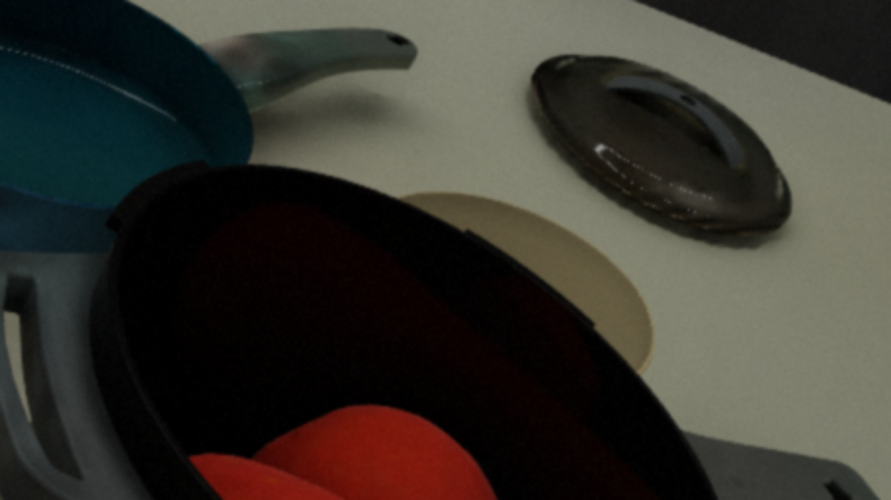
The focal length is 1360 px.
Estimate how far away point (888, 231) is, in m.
0.562
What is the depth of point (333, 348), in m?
0.272
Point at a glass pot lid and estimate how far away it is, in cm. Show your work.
Pixel: (702, 163)
Edges: (533, 70), (790, 213)
Span in the image = sqrt((790 - 533)^2 + (213 - 70)^2) = 294 px
True span ≈ 11.3 cm
Distance = focal length * true span / span in the image = 1360 * 11.3 / 294 = 52.3 cm
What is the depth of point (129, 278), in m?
0.225
